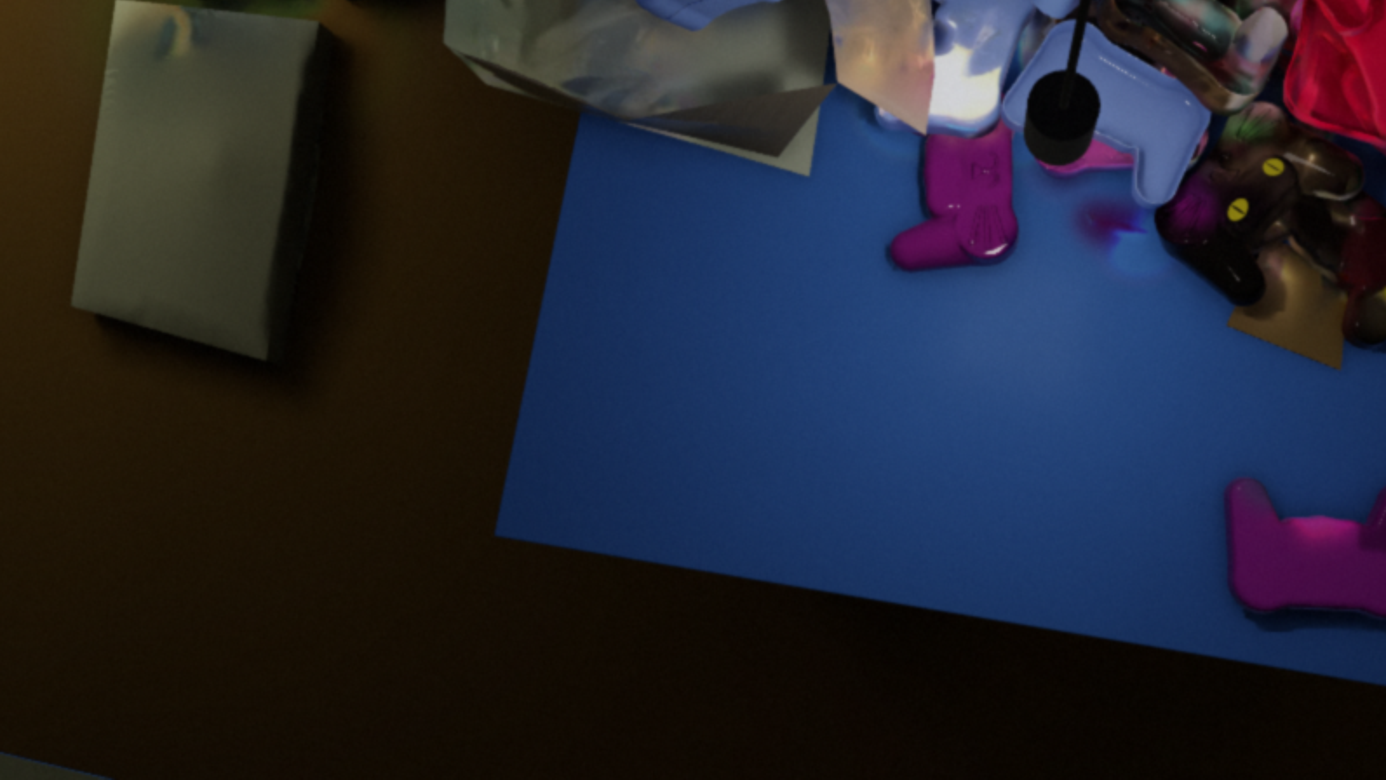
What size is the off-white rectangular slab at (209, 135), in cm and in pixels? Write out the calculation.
Actual span: about 31.3 cm
Endpoints: (180, 335), (228, 10)
Span in the image = sqrt((228 - 180)^2 + (335 - 10)^2) = 329 px
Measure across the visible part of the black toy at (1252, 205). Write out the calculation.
Actual span: about 11.9 cm
Endpoints: (1197, 275), (1311, 132)
Span in the image = sqrt((1311 - 1197)^2 + (275 - 132)^2) = 183 px
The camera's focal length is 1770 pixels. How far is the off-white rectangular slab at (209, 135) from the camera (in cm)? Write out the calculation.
Distance = focal length * actual span / span in the image = 1770 * 31.3 / 329 = 168.4 cm
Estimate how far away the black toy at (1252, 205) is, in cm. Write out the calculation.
Distance = focal length * actual span / span in the image = 1770 * 11.9 / 183 = 115.1 cm
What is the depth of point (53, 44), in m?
1.753
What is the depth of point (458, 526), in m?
1.656
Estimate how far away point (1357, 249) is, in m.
1.146
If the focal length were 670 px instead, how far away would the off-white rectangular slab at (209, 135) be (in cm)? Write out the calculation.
Distance = focal length * actual span / span in the image = 670 * 31.3 / 329 = 63.7 cm
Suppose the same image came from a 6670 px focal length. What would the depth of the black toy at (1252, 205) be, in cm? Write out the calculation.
Distance = focal length * actual span / span in the image = 6670 * 11.9 / 183 = 433.7 cm
